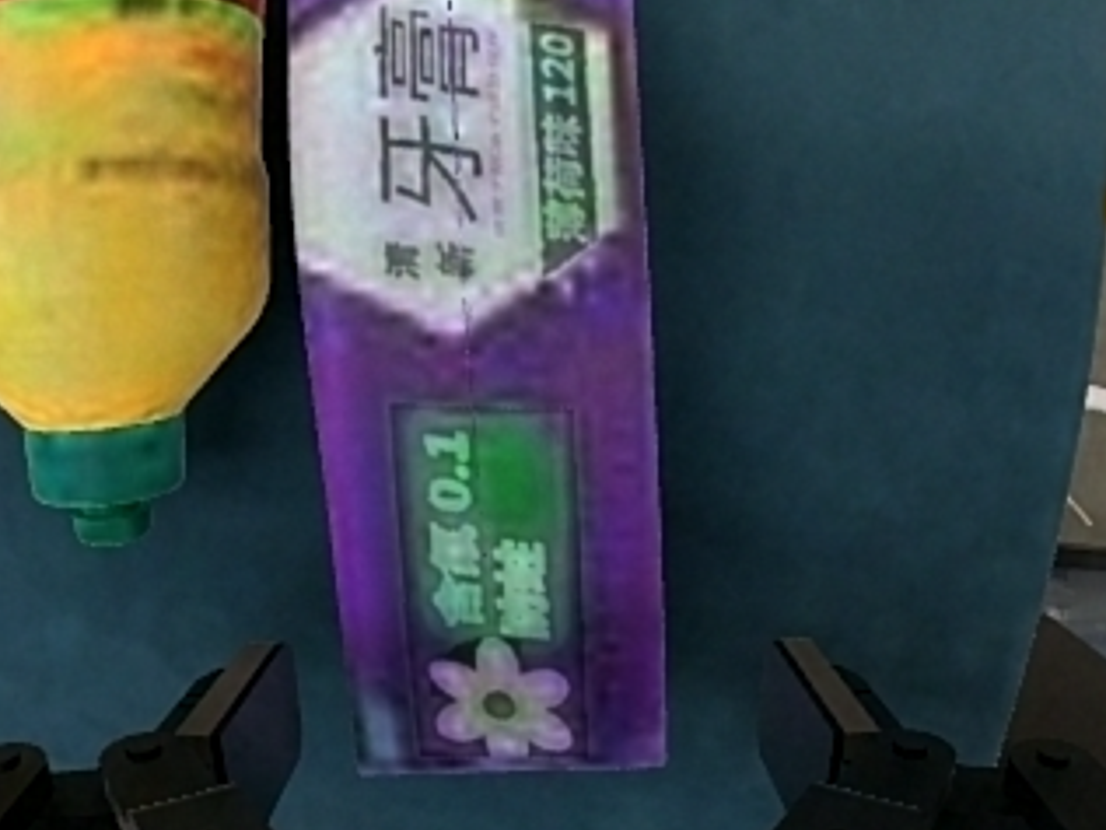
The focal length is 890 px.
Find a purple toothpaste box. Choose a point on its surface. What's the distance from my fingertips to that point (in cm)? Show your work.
Where the fingertips would meet: pixel (529, 687), depth ≈ 15.0 cm
Purple toothpaste box: pixel (446, 285), depth ≈ 12.7 cm
Ahead = object depth - fingertip depth = 12.7 - 15.0 = -2.3 cm
Right of the fingertips ≈ -1.2 cm
Down from the fingertips ≈ -6.3 cm
Total distance = sqrt(ahead^2 + right^2 + down^2) = sqrt((-2.3)^2 + (-1.2)^2 + (-6.3)^2) = 6.8 cm
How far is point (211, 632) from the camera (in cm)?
18.3
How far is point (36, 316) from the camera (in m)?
0.107
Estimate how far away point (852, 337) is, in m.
0.168
